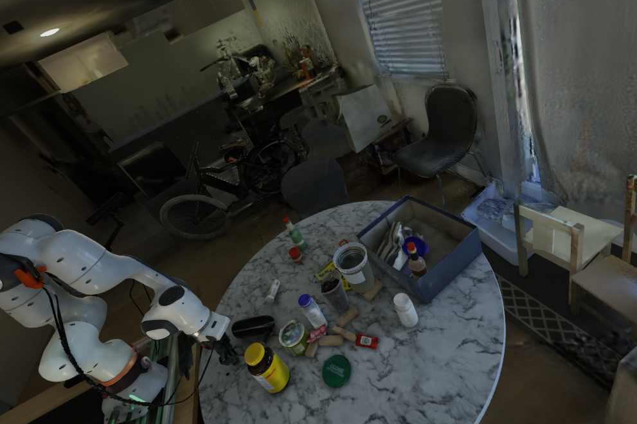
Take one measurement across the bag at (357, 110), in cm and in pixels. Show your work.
Physical size ≈ 46.9 cm
Opposite edges: (343, 91), (377, 137)
Size in pixels = √((377 − 343)² + (137 − 91)²) = 57 px
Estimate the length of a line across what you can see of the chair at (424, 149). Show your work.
Physical size ≈ 52.8 cm
Opposite edges: (393, 155), (473, 142)
Size in pixels = √((473 − 393)² + (155 − 142)²) = 81 px
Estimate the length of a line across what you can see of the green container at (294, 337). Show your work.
Physical size ≈ 10.2 cm
Opposite edges: (284, 324), (305, 350)
Size in pixels = √((305 − 284)² + (350 − 324)²) = 33 px
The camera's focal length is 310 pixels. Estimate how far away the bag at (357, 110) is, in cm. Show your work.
Depth = focal length × physical size ÷ size in pixels = 310 × 46.9 ÷ 57 = 255.1 cm
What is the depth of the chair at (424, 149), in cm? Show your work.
Depth = focal length × physical size ÷ size in pixels = 310 × 52.8 ÷ 81 = 202.1 cm
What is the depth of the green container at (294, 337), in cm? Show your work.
Depth = focal length × physical size ÷ size in pixels = 310 × 10.2 ÷ 33 = 95.8 cm
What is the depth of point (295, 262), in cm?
129.9
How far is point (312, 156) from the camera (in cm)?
278.7
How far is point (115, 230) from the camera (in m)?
1.310
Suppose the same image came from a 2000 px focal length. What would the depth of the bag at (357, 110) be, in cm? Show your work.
Depth = focal length × physical size ÷ size in pixels = 2000 × 46.9 ÷ 57 = 1645.6 cm
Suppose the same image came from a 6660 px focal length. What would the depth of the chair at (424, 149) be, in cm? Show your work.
Depth = focal length × physical size ÷ size in pixels = 6660 × 52.8 ÷ 81 = 4341.3 cm
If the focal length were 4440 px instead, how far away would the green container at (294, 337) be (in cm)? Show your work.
Depth = focal length × physical size ÷ size in pixels = 4440 × 10.2 ÷ 33 = 1372.4 cm
